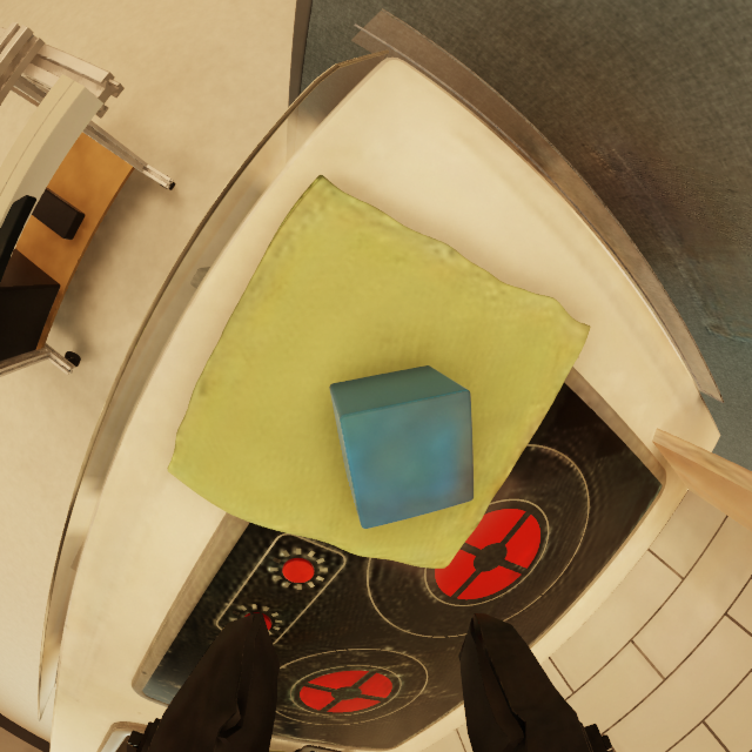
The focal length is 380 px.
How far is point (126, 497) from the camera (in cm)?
11.5
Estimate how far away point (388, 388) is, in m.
0.094
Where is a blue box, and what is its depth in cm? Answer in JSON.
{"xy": [418, 423], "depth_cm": 8.3}
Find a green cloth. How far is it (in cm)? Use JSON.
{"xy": [411, 310], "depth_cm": 10.6}
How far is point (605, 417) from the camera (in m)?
0.142
